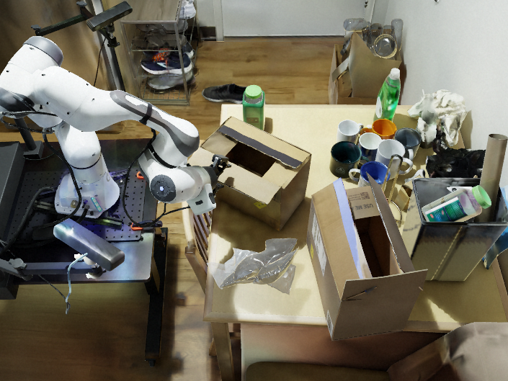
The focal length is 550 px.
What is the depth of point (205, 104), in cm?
333.6
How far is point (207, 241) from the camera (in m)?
2.056
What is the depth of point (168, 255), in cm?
268.0
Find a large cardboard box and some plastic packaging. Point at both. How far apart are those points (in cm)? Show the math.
Large cardboard box: pixel (349, 276), depth ≈ 139.2 cm
Plastic packaging: pixel (269, 266), depth ≈ 159.6 cm
Gap in the image plane ≈ 18.1 cm
Depth gap = 159.6 - 139.2 = 20.4 cm
Total distance = √(gap in the image plane² + depth gap²) = √(18.1² + 20.4²) = 27.3 cm
